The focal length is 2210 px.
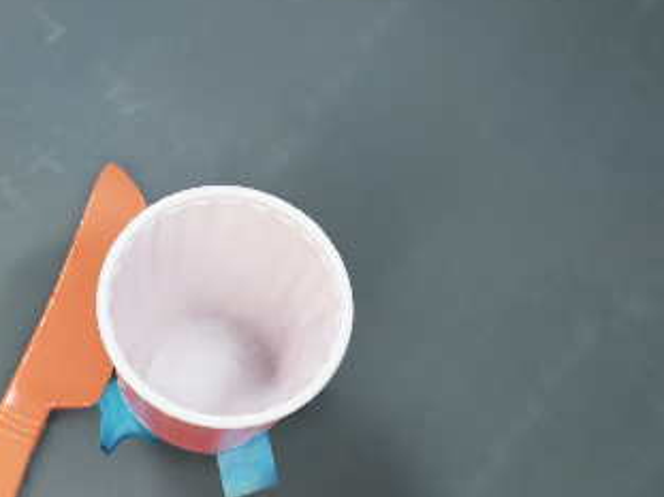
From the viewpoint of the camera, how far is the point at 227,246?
3.033 ft

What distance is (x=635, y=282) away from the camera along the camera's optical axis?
1015 millimetres

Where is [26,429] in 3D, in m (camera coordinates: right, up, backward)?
(-0.132, -0.079, -0.949)

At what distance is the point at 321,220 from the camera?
100.6 cm

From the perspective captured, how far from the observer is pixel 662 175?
1.035 meters

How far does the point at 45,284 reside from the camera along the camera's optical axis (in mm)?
980

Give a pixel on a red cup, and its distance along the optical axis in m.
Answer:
(208, 361), 0.975 m

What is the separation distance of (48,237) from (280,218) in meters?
0.144

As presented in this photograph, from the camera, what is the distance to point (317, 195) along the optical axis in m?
1.010

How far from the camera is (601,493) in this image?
98.0cm

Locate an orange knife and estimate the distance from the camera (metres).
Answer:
(69, 376), 0.963 metres

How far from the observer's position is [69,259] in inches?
38.62

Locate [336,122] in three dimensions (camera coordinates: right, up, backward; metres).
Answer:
(0.002, 0.058, -1.023)
